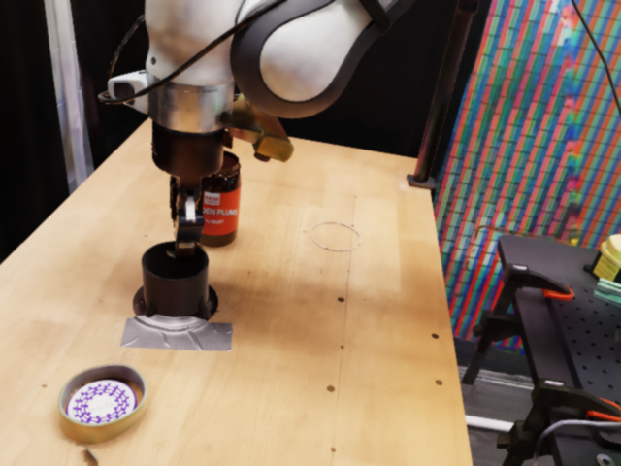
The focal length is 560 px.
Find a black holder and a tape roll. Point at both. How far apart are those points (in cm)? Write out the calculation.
Black holder: at (187, 294), depth ≈ 65.8 cm
Tape roll: at (114, 427), depth ≈ 52.3 cm
Offset across the image ≈ 11.6 cm
Depth offset = 65.8 - 52.3 = 13.5 cm
Straight-line distance = √(offset across the image² + depth offset²) = √(11.6² + 13.5²) = 17.8 cm
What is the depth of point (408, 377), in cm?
65.3
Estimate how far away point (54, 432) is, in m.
0.53
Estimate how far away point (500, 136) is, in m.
1.41
